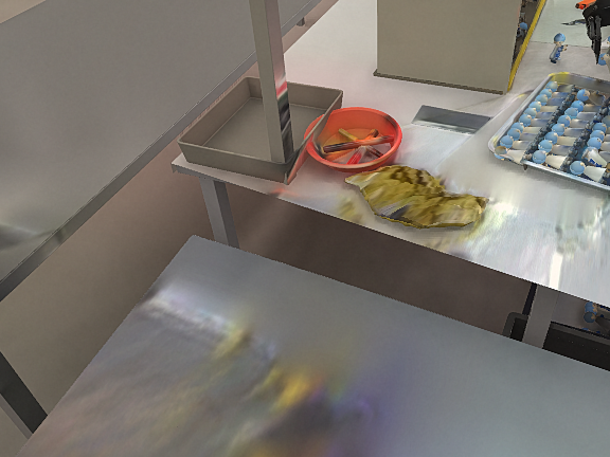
Looking at this photo, what's the depth of the red basin near x=341, y=140? A rough figure will do.

about 44 in

Is it the surface at x=393, y=18 or the surface at x=307, y=136 that's closer to the camera?

the surface at x=307, y=136

Estimate depth: the surface at x=407, y=11. A rough figure will do.

about 46 in

Can you measure the grey rectangular slab near x=440, y=114 to the red basin near x=341, y=140? A rough figure will do.

about 9 in

Let me know the depth of the grey rectangular slab near x=440, y=114. A rough figure will do.

about 45 in

Checking: how far is the surface at x=257, y=166 from my camera right now? A rough figure will do.

about 40 in

The surface at x=295, y=110 — depth? A rough figure will do.

about 47 in

